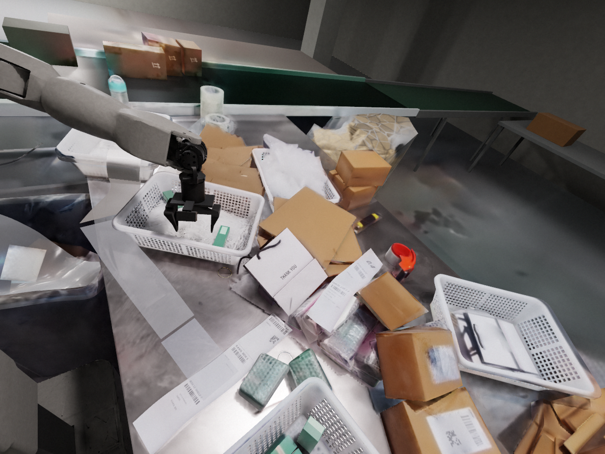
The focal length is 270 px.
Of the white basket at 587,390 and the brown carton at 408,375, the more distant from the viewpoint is the white basket.
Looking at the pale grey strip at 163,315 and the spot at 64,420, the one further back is the spot at 64,420.
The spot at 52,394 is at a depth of 936 mm.
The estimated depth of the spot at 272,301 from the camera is 812 mm.
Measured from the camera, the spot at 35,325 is 862 mm away.
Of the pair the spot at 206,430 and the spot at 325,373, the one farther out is the spot at 325,373.
